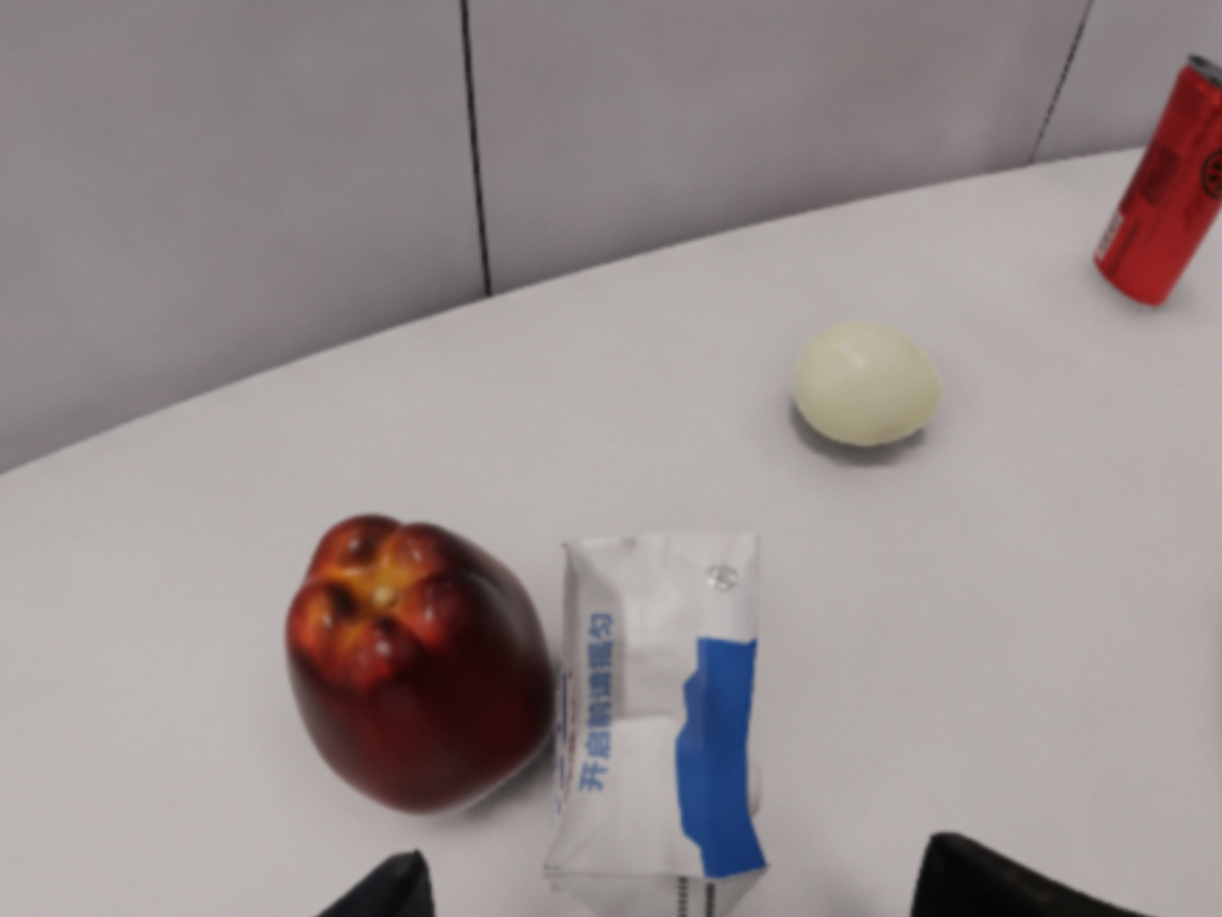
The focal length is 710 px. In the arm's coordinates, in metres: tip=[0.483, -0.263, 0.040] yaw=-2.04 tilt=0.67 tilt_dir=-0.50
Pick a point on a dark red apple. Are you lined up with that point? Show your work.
Dark red apple: at (427, 657)
Going straight down, the gripper lands at: (640, 903)
Offset right in the picture ≈ -0.048 m
Offset up in the picture ≈ 0.051 m
Picture right, in the arm's axes = (cos(yaw), sin(yaw)) = (cos(-2.04), sin(-2.04)) = (-0.452, -0.892)
Picture up, in the arm's axes = (-sin(yaw), cos(yaw)) = (0.892, -0.452)
Move = offset right · picture right + offset up · picture up = -0.048 · (-0.452, -0.892) + 0.051 · (0.892, -0.452) = (0.067, 0.020) m
New position = tip + move = (0.483, -0.263) + (0.067, 0.020) = (0.550, -0.243) m
Length of the move = √(0.067² + 0.020²) = 0.070 m
Lined up (within 0.02 m)? 0.070 ≥ 0.02, so no
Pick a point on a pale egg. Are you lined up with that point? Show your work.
Pale egg: at (864, 385)
Going straight down, the gripper lands at: (640, 903)
Offset right in the picture ≈ 0.081 m
Offset up in the picture ≈ 0.161 m
Picture right, in the arm's axes = (cos(yaw), sin(yaw)) = (cos(-2.04), sin(-2.04)) = (-0.452, -0.892)
Picture up, in the arm's axes = (-sin(yaw), cos(yaw)) = (0.892, -0.452)
Move = offset right · picture right + offset up · picture up = 0.081 · (-0.452, -0.892) + 0.161 · (0.892, -0.452) = (0.107, -0.145) m
New position = tip + move = (0.483, -0.263) + (0.107, -0.145) = (0.590, -0.408) m
Length of the move = √(0.107² + (-0.145)²) = 0.180 m
Lined up (within 0.02 m)? 0.180 ≥ 0.02, so no
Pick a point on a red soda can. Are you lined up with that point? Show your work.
Red soda can: at (1175, 172)
Going straight down, the gripper lands at: (640, 903)
Offset right in the picture ≈ 0.289 m
Offset up in the picture ≈ 0.275 m
Picture right, in the arm's axes = (cos(yaw), sin(yaw)) = (cos(-2.04), sin(-2.04)) = (-0.452, -0.892)
Picture up, in the arm's axes = (-sin(yaw), cos(yaw)) = (0.892, -0.452)
Move = offset right · picture right + offset up · picture up = 0.289 · (-0.452, -0.892) + 0.275 · (0.892, -0.452) = (0.115, -0.382) m
New position = tip + move = (0.483, -0.263) + (0.115, -0.382) = (0.598, -0.645) m
Length of the move = √(0.115² + (-0.382)²) = 0.399 m
Lined up (within 0.02 m)? 0.399 ≥ 0.02, so no
